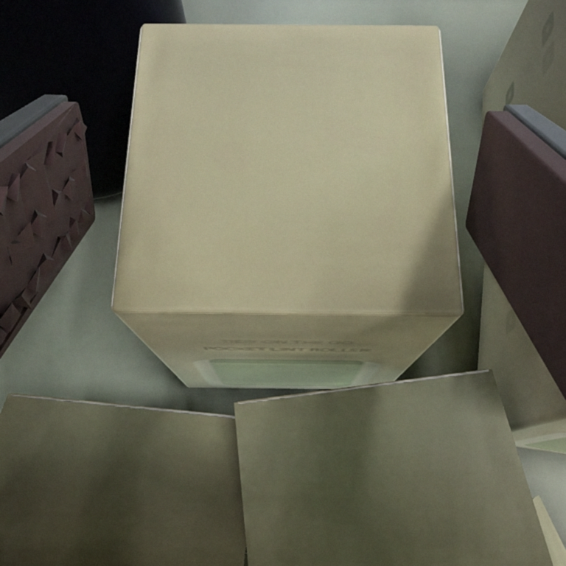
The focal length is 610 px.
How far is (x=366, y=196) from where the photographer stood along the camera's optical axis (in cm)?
8.9

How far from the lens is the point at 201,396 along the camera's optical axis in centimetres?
14.8

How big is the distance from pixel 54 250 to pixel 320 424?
5.6 centimetres

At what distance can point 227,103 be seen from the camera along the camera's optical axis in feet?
0.31

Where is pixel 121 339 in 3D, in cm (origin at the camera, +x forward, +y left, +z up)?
(15.3, 4.0, -1.4)

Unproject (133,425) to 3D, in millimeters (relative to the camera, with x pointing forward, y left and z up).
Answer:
(114, 28, -27)

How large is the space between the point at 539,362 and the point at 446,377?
1.7 centimetres

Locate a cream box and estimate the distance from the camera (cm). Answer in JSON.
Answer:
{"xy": [227, 225], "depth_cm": 8.8}

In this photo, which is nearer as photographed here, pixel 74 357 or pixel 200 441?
pixel 200 441

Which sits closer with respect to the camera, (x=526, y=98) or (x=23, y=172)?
(x=23, y=172)

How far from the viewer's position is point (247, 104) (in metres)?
0.09

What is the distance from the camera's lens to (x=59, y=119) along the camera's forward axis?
84mm

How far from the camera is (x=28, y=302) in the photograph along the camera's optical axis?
73mm

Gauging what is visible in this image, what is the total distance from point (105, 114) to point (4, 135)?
60 millimetres

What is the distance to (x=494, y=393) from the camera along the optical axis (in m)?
0.11

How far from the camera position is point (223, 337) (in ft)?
0.32

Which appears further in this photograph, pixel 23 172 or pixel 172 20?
pixel 172 20
